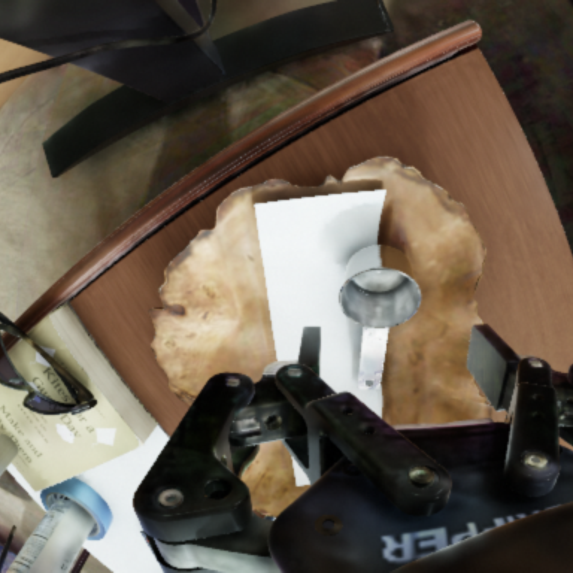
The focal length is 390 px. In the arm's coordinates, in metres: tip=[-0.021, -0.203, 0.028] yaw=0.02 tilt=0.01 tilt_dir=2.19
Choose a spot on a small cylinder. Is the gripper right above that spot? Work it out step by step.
Small cylinder: at (0, 454)
Spot straight below the gripper: (368, 277)
Offset right in the image ≈ -0.365 m
Offset up in the image ≈ -0.177 m
Image right, in the arm's axes = (cos(yaw), sin(yaw)) = (cos(0.02), sin(0.02)) = (1.000, 0.020)
Image up, in the arm's axes = (-sin(yaw), cos(yaw)) = (-0.020, 1.000)
Move = offset right × image right + offset up × image up = -0.365 × (1.000, 0.020) + (-0.177) × (-0.020, 1.000) = (-0.361, -0.184) m
Target = tip + move = (-0.021, -0.203) + (-0.361, -0.184) = (-0.382, -0.387) m
Length of the move = √((-0.361)² + (-0.184)²) = 0.405 m
Lined up (within 0.02 m)? 0.405 ≥ 0.02, so no
